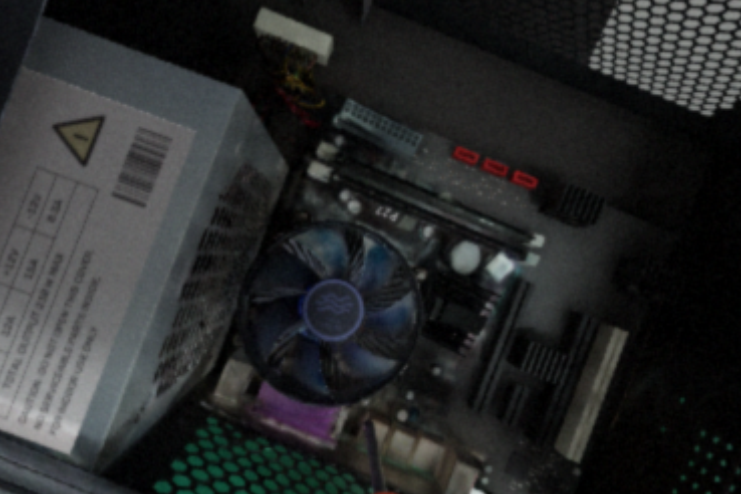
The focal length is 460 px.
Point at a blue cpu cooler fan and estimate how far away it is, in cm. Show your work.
Pixel: (302, 300)
Endpoints: (239, 292), (419, 333)
Size in the image = √((419 - 239)² + (333 - 292)²) = 185 px
Physical size ≈ 9.7 cm
Distance = focal length · physical size / size in the image = 460 · 9.7 / 185 = 24.1 cm
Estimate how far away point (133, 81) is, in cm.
15.5
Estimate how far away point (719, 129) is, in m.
0.29
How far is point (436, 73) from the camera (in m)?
0.31
